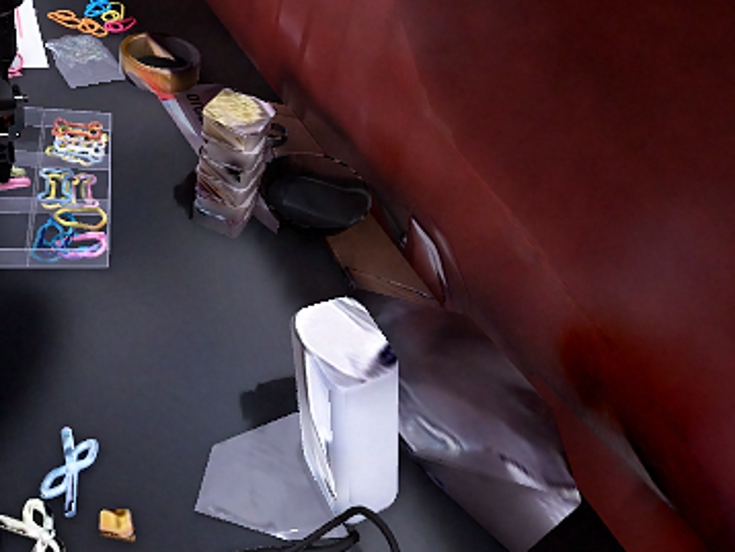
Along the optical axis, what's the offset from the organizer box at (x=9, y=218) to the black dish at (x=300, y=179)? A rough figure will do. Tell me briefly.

By about 5 inches.

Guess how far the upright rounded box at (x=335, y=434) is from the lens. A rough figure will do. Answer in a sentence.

It's about 18 inches away.

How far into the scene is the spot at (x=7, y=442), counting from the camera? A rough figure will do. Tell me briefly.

About 19 inches.

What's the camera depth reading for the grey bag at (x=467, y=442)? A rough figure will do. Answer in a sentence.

I'd estimate 20 inches.

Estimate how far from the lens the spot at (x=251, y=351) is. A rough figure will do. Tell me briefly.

About 23 inches from the camera.

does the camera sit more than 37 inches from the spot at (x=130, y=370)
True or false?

False.

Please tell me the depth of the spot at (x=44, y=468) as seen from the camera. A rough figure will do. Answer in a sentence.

The spot at (x=44, y=468) sits about 19 inches away.

